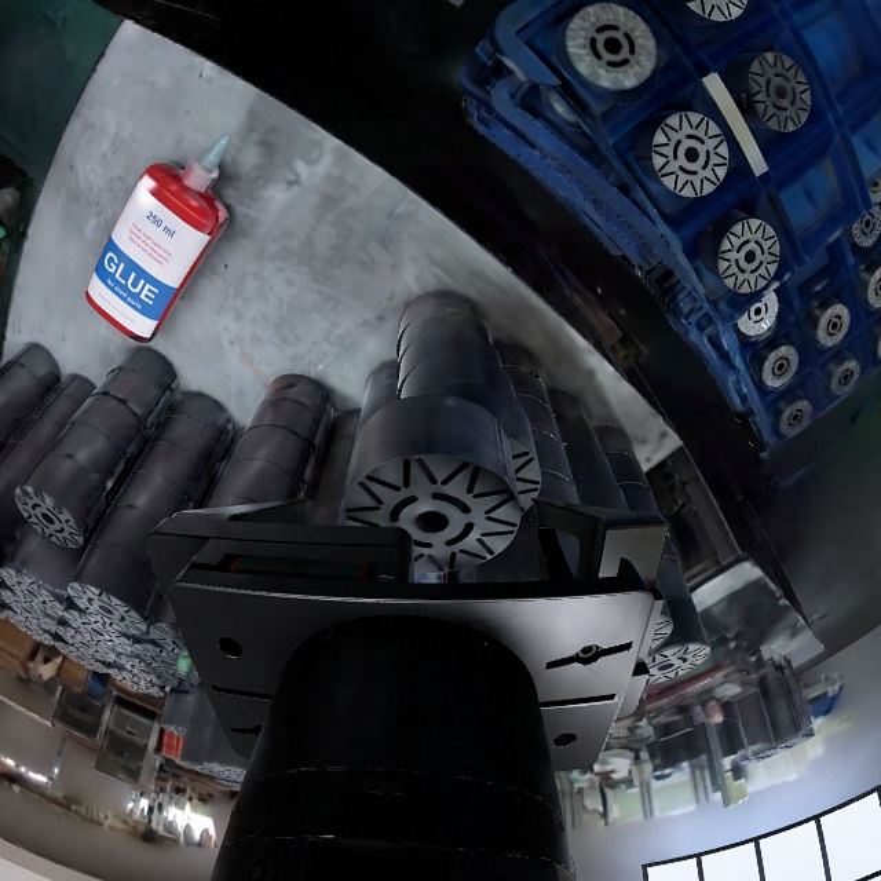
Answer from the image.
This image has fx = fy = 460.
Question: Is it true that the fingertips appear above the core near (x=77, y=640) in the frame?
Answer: yes

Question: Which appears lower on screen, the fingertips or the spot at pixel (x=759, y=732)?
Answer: the spot at pixel (x=759, y=732)

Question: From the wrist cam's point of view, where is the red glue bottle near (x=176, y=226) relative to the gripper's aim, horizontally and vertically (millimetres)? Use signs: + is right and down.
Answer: [-199, -156]

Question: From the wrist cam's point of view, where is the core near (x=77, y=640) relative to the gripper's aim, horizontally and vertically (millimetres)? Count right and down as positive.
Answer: [-376, 222]

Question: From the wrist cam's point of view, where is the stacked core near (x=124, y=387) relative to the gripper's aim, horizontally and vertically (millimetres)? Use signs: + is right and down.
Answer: [-290, -23]

